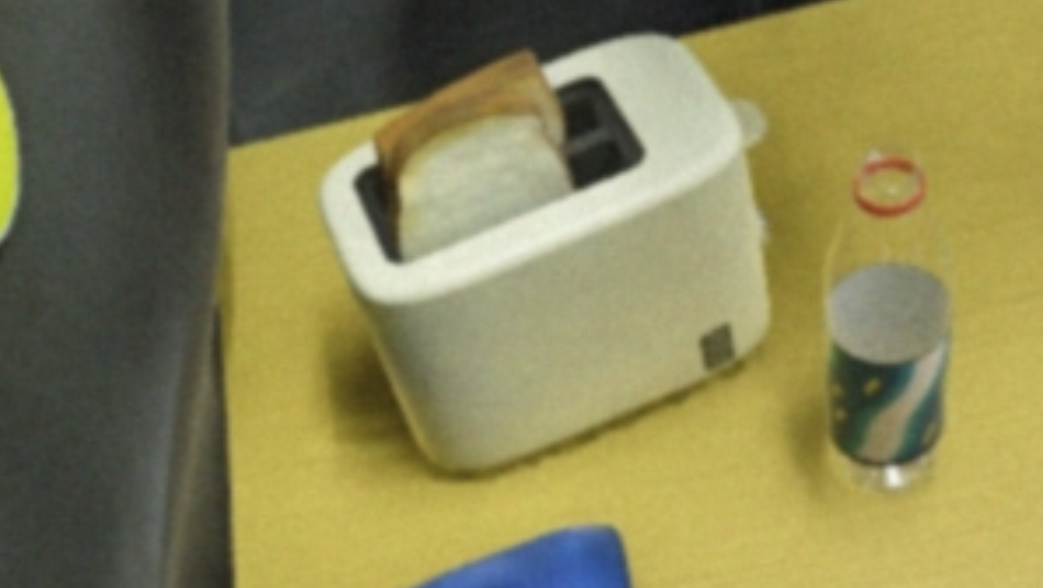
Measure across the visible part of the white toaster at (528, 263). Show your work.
Actual size ≈ 21.5 cm
Endpoints: (368, 332), (748, 169)
Size in the image = sqrt((748 - 368)^2 + (332 - 169)^2) = 413 px
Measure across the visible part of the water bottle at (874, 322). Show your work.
Actual size ≈ 6.1 cm
Endpoints: (822, 322), (952, 322)
Size in the image = 952 - 822 = 130 px
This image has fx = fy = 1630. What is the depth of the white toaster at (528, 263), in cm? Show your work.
Distance from the camera = focal length * actual size / size in the image = 1630 * 21.5 / 413 = 84.9 cm
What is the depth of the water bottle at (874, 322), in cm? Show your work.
Distance from the camera = focal length * actual size / size in the image = 1630 * 6.1 / 130 = 76.5 cm
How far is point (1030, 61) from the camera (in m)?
1.055
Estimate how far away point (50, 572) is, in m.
0.634
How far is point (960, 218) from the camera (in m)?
0.994
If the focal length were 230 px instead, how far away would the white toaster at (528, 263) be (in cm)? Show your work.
Distance from the camera = focal length * actual size / size in the image = 230 * 21.5 / 413 = 12.0 cm
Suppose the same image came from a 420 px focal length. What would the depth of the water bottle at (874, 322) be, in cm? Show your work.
Distance from the camera = focal length * actual size / size in the image = 420 * 6.1 / 130 = 19.7 cm
